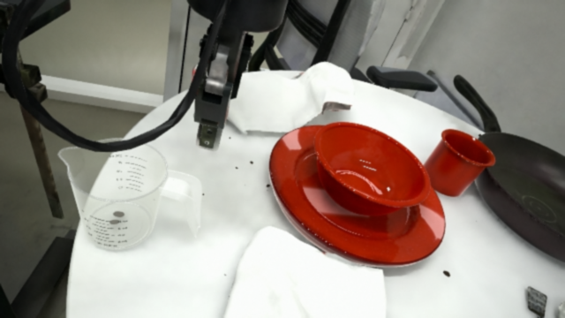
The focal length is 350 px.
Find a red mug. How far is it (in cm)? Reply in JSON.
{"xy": [454, 155], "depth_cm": 54.9}
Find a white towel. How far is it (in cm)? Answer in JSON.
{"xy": [292, 98], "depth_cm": 61.9}
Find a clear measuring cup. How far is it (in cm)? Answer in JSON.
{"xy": [109, 216], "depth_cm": 30.3}
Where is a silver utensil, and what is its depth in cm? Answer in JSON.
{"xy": [545, 297], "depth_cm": 46.5}
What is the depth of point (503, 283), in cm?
47.4
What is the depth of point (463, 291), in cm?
44.2
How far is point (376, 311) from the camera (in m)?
0.339
